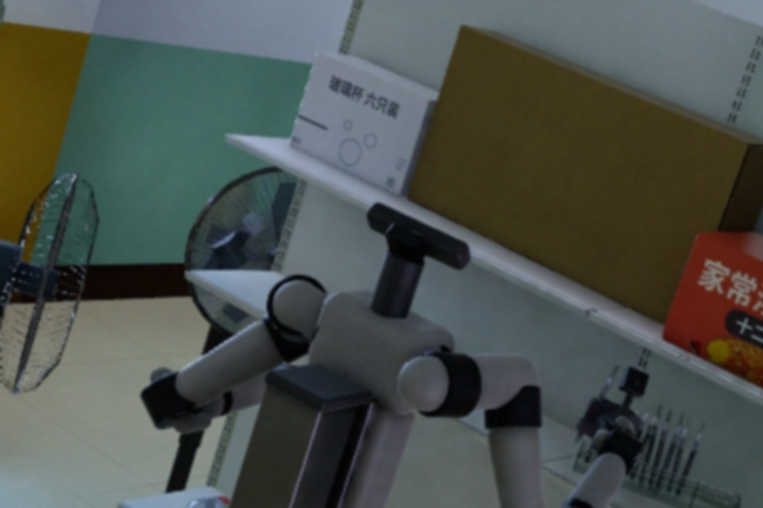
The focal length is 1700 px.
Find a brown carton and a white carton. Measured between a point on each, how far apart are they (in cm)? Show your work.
Brown carton: at (493, 138), depth ≈ 326.5 cm
White carton: at (337, 123), depth ≈ 344.4 cm
Difference across the image ≈ 32.4 cm
Depth difference = 344.4 - 326.5 = 17.9 cm
Straight-line distance = sqrt(difference across the image^2 + depth difference^2) = sqrt(32.4^2 + 17.9^2) = 37.0 cm
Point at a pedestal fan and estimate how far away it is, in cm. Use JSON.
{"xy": [15, 277], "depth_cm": 332.6}
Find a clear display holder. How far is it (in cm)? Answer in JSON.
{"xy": [638, 480], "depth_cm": 308.0}
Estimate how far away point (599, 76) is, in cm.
322.2
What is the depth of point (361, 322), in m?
2.534
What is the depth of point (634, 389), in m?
2.918
